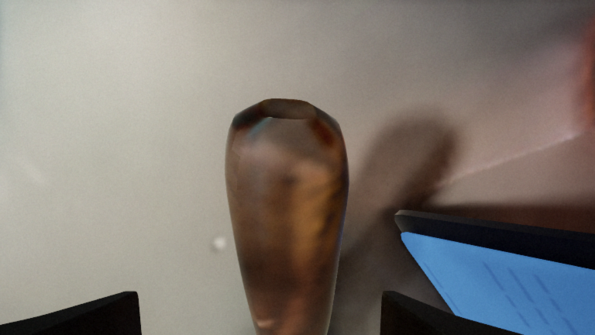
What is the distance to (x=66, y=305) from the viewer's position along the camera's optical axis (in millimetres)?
219

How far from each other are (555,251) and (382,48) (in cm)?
9.7

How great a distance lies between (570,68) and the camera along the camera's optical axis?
0.203 m

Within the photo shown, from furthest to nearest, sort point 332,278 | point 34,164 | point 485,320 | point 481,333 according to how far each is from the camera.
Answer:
point 34,164, point 485,320, point 332,278, point 481,333

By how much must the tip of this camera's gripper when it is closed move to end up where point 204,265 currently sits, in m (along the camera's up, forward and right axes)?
(-0.002, 0.085, -0.026)

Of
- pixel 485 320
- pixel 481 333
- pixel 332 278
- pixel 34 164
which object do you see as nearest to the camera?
pixel 481 333

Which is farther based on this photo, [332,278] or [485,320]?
[485,320]

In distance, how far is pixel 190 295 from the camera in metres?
0.219

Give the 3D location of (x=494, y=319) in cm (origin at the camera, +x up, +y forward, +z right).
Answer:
(-4.6, 18.0, 6.0)

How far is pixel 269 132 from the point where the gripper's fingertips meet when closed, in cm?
4.8

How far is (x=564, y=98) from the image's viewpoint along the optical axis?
0.674 feet

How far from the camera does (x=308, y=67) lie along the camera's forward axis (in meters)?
0.202

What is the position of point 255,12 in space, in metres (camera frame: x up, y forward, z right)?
(0.052, 0.199, -0.014)

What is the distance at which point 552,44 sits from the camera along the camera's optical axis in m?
0.202

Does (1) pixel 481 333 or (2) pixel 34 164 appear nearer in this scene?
(1) pixel 481 333

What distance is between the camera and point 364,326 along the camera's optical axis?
0.728 ft

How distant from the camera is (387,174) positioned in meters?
0.210

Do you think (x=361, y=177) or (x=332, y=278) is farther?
(x=361, y=177)

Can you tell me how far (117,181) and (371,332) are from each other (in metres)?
0.109

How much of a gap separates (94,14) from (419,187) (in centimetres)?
12.6

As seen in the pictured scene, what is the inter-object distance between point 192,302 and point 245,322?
0.021 meters

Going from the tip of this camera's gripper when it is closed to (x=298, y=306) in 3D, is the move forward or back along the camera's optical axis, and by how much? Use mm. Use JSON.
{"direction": "forward", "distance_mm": 27}

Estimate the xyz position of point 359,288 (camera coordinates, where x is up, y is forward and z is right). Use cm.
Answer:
(-4.5, 21.9, 2.3)

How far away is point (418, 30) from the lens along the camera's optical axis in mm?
200

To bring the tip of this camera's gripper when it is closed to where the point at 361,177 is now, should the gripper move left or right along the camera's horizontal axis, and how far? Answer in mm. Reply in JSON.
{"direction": "right", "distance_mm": 31}

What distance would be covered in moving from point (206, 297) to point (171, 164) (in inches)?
2.01
